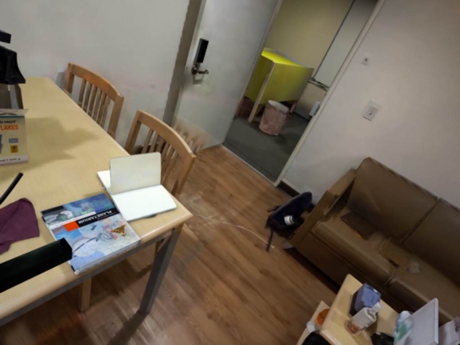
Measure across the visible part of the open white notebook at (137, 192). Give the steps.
Actual span: about 24.1 cm
Edges: (126, 155), (145, 218)
Apparent span = sqrt((145 - 126)^2 + (218 - 155)^2) = 66 px
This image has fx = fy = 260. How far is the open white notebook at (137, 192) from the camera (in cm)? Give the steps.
Distance = focal length * actual span / apparent span = 260 * 24.1 / 66 = 94.9 cm
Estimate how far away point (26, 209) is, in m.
0.802
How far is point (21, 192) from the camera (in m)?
0.851
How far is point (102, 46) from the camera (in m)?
1.728
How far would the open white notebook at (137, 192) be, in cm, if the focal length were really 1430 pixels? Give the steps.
Distance = focal length * actual span / apparent span = 1430 * 24.1 / 66 = 522.2 cm
